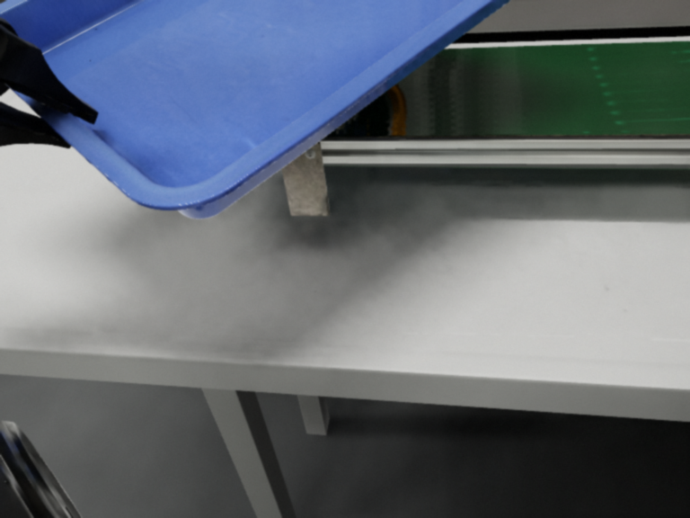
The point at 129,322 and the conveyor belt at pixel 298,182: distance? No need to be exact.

0.16 m

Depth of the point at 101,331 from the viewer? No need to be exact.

0.39 m

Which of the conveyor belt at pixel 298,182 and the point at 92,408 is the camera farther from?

the point at 92,408

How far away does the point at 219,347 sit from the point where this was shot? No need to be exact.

0.37 m

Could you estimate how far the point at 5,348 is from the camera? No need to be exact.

0.39 m

